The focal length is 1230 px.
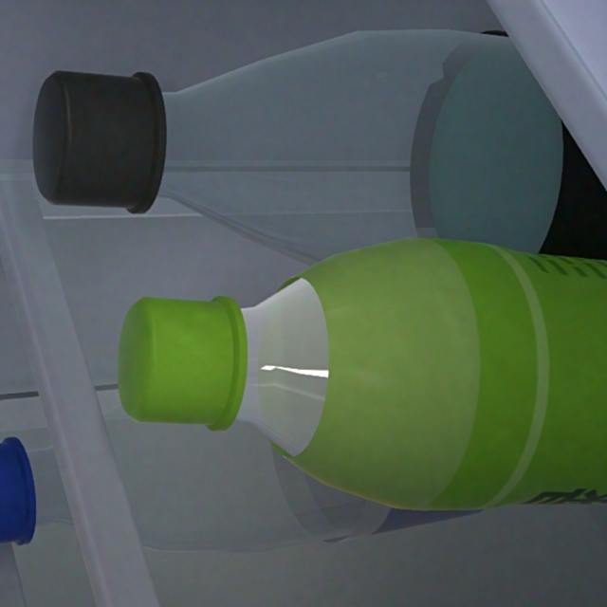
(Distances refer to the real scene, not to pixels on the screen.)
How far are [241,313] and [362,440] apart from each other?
0.041 meters

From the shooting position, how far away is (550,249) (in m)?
0.353

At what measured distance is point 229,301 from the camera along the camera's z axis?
29.3 centimetres

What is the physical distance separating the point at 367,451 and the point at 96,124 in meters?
0.106

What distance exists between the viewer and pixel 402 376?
28.5cm

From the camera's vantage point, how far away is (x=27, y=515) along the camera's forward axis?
382mm

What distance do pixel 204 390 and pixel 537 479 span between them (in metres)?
0.088

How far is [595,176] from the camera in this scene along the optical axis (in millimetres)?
348

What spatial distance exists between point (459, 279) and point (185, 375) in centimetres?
7.0

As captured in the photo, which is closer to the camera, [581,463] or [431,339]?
[431,339]

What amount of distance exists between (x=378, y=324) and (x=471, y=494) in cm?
5.1

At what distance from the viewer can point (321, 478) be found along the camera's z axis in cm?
30.5

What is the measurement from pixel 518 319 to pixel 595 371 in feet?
0.082

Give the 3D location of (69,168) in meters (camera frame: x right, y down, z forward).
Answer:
(-0.058, -0.034, 0.306)

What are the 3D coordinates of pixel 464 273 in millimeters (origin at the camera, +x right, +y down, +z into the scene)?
(39, -7, 298)

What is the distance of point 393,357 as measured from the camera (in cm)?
28.5

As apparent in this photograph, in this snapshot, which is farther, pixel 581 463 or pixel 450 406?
pixel 581 463

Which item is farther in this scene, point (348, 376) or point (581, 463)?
point (581, 463)

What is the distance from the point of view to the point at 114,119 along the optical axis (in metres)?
0.309

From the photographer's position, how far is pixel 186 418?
28.8 centimetres

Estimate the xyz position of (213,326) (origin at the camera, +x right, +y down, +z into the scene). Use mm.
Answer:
(-21, 5, 285)
